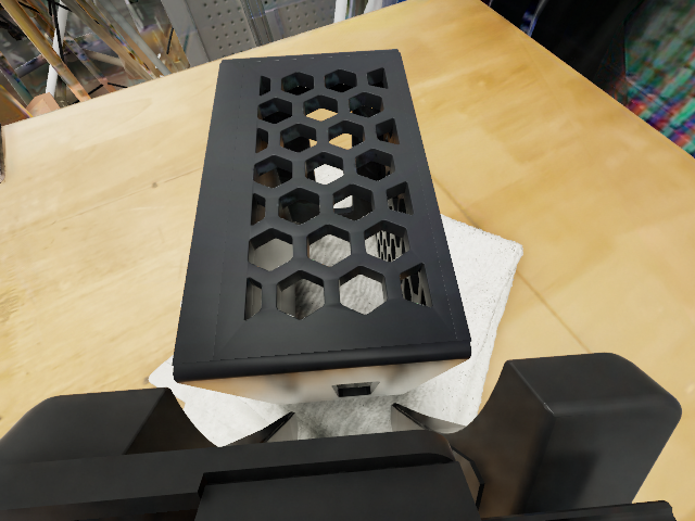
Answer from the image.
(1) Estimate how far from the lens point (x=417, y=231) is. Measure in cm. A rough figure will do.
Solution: 10 cm from the camera.
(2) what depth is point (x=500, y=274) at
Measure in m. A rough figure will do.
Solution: 0.23 m from the camera.
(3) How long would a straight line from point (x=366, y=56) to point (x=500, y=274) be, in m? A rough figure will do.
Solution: roughly 0.17 m
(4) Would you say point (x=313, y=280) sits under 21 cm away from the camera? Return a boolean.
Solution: true
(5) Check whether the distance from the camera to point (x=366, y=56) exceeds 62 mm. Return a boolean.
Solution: true
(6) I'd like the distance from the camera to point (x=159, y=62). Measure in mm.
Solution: Around 1214 mm.
